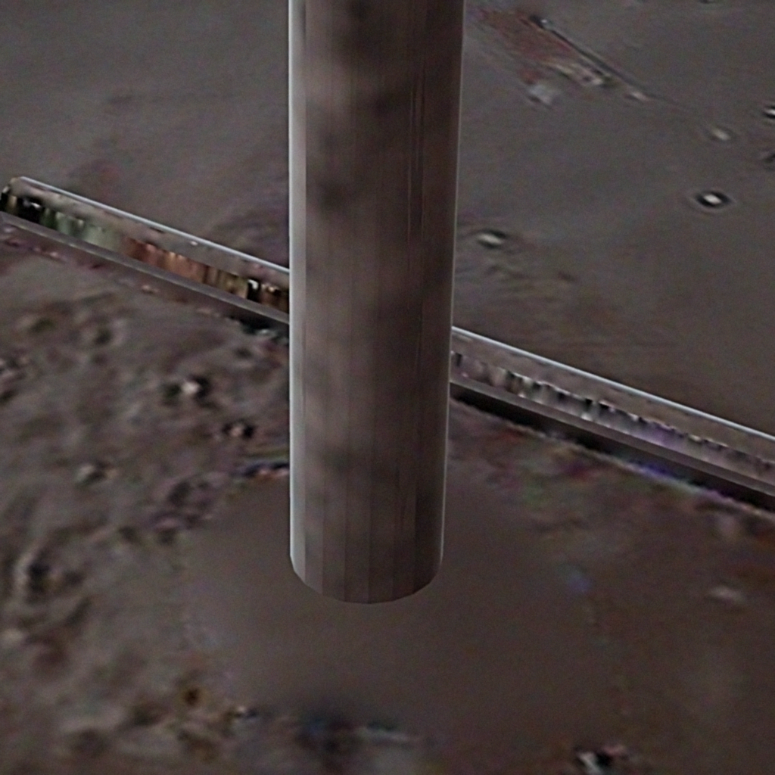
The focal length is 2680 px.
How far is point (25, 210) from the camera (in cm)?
113.4
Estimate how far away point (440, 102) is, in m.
0.835
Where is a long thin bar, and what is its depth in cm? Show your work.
Location: (652, 422)
Edges: (604, 436), (622, 385)
Size in the image = √((622 − 604)² + (436 − 385)²) = 54 px
Physical size ≈ 2.1 cm
Distance = focal length × physical size ÷ size in the image = 2680 × 2.1 ÷ 54 = 104.2 cm
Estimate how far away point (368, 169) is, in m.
0.839
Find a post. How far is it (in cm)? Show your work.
Location: (349, 487)
Edges: (290, 301), (453, 301)
Size in the image = 453 − 290 = 163 px
Physical size ≈ 5.4 cm
Distance = focal length × physical size ÷ size in the image = 2680 × 5.4 ÷ 163 = 88.8 cm
